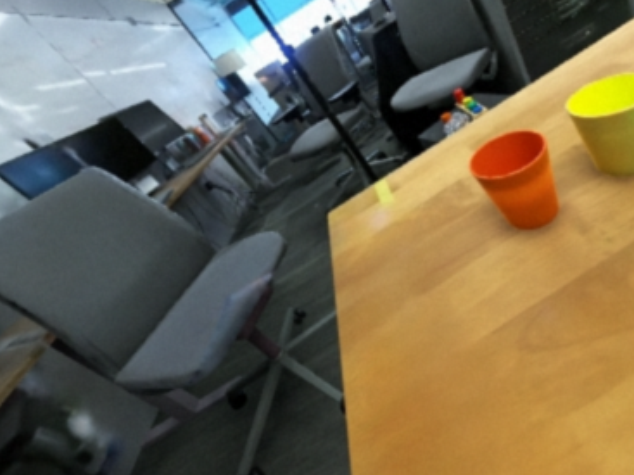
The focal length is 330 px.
**Could you estimate how far the spot at [158, 377] is from the camera?
Options: 1052 millimeters | 630 millimeters**
1052 millimeters

**So how far is the yellow cup seen at [622, 147] from the orange cup seen at [512, 183]?
Options: 164 millimeters | 113 millimeters**
113 millimeters

**Work out how far the yellow cup seen at [622, 147] is from the camera's viewpoint.
Options: 71 millimeters | 129 millimeters | 233 millimeters**
233 millimeters

